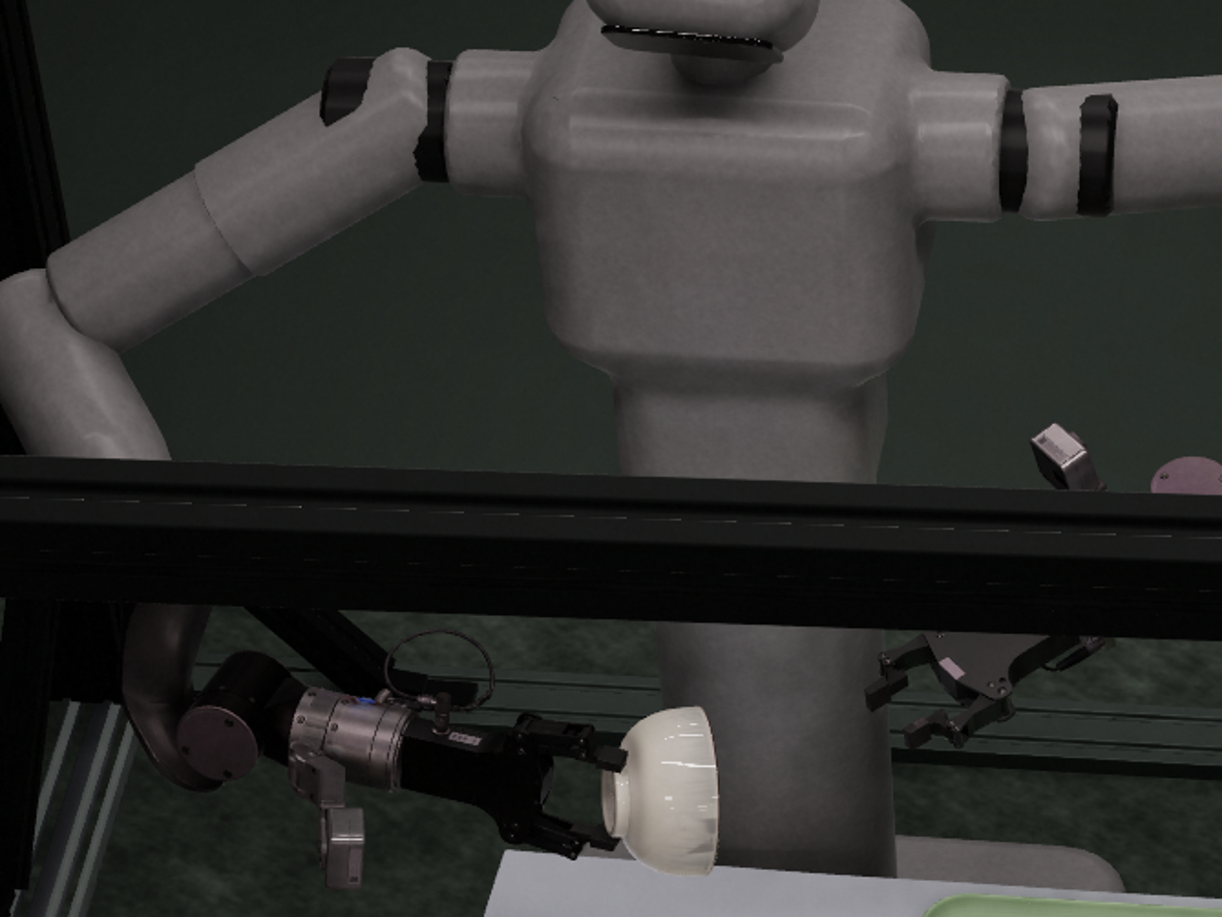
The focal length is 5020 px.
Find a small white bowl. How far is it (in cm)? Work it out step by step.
Pixel: (662, 762)
Opposite edges: (660, 712), (660, 872)
Apparent size = 872 - 712 = 160 px
Real size ≈ 10.6 cm
Distance from the camera = focal length * real size / apparent size = 5020 * 10.6 / 160 = 332.6 cm
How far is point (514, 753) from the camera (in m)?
3.314
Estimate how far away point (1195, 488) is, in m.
3.503
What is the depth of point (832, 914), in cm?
362.7
